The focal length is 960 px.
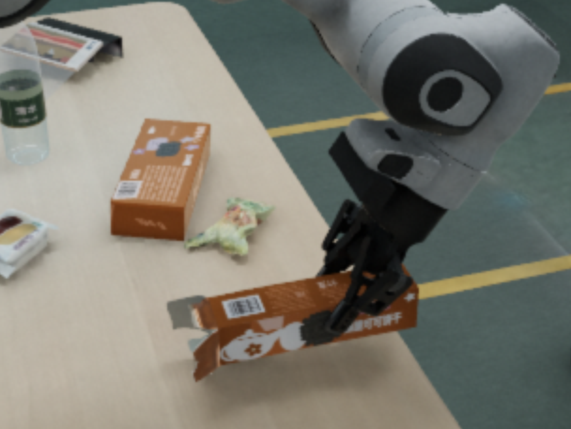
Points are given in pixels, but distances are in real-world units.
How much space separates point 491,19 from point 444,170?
0.138m

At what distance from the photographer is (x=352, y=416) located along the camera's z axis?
3.128ft

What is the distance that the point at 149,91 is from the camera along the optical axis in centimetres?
151.1

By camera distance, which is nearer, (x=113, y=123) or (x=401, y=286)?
(x=401, y=286)

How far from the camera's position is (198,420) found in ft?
3.090

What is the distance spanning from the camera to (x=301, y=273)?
1.140 meters

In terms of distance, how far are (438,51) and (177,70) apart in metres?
0.847

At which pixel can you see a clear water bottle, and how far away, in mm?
(19, 147), 1295 mm

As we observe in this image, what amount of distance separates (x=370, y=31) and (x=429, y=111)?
8.7 centimetres

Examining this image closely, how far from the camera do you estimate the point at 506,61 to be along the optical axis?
2.727 ft

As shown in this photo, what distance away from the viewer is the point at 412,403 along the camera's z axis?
3.186ft

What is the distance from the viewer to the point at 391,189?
0.865 meters

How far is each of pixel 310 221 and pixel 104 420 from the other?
41.0cm

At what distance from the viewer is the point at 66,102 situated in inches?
58.02

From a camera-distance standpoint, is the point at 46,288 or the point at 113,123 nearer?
the point at 46,288

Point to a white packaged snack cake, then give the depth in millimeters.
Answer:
[29,238], 1129 millimeters

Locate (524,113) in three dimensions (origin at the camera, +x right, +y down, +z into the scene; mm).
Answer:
(214, -90, 868)

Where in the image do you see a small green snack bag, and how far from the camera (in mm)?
[230, 238], 1168 mm

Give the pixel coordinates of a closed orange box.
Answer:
(162, 183)

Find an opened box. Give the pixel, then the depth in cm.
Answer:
(237, 339), 94.2 cm

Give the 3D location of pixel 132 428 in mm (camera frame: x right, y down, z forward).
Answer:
(-150, 209, 931)

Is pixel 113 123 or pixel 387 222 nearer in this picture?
pixel 387 222
